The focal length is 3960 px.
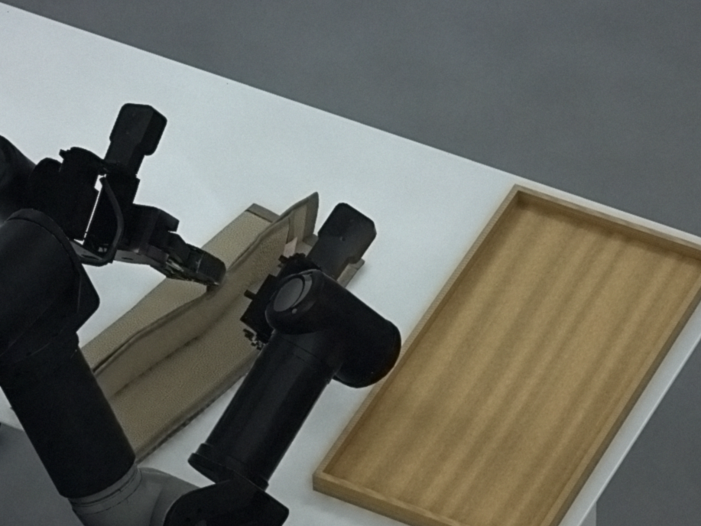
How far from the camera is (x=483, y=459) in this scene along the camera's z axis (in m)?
4.28

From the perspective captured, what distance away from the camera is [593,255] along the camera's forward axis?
449.3 centimetres

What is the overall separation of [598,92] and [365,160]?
1.31 meters

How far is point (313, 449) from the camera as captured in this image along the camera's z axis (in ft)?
14.13

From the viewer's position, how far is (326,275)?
3960 mm

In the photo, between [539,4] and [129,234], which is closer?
[129,234]

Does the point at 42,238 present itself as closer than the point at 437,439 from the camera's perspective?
Yes

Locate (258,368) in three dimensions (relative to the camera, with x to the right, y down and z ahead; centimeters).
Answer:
(-9.2, 10.5, 394.6)

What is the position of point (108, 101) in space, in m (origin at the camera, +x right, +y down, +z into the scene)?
(-0.288, -0.193, 4.717)

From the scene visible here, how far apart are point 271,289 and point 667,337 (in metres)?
0.55

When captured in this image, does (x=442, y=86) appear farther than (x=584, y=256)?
Yes

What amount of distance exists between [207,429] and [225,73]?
1.68 metres

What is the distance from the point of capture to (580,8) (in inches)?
237.21

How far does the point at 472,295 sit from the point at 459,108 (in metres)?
1.44

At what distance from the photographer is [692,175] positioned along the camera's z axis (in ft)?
18.87

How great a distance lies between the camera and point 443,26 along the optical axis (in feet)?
19.71

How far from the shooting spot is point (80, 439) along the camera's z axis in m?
3.80

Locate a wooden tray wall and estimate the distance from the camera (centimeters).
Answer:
[361, 414], 430.7 centimeters
